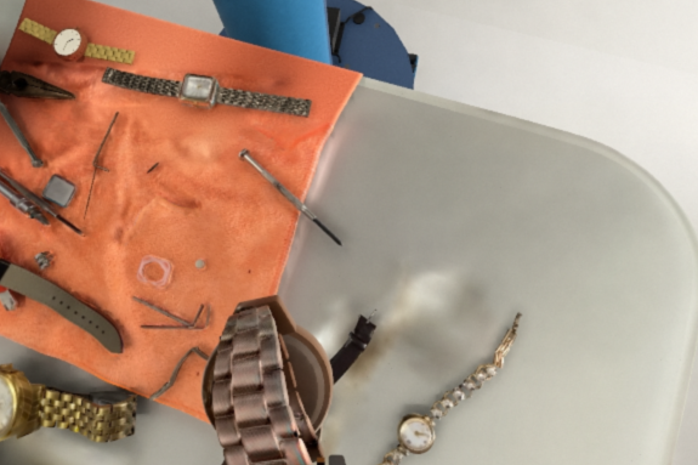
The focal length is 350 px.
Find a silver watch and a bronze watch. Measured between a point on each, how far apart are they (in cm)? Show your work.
Silver watch: at (194, 95), depth ~ 26.0 cm
Bronze watch: at (268, 387), depth ~ 7.7 cm
Offset in the image plane ~ 17.0 cm
Depth offset = 26.0 - 7.7 = 18.3 cm
Distance = sqrt(offset in the image plane**2 + depth offset**2) = sqrt(17.0**2 + 18.3**2) = 25.0 cm
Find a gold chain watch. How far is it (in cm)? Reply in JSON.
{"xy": [410, 438], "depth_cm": 21.7}
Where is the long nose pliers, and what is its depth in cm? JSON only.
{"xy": [20, 89], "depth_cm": 27.4}
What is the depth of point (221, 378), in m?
0.080
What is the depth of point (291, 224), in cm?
24.9
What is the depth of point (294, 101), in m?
0.256
